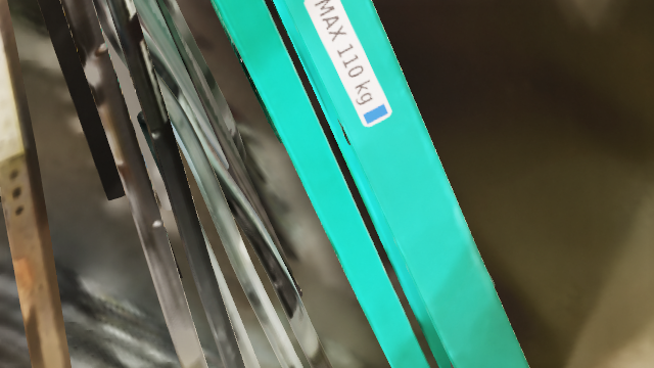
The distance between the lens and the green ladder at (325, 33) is 240 cm.
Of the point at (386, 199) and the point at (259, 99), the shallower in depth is the point at (386, 199).
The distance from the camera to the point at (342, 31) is 241 cm.
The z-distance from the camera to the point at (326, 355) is 289 cm.
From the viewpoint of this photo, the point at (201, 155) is 253 cm away.
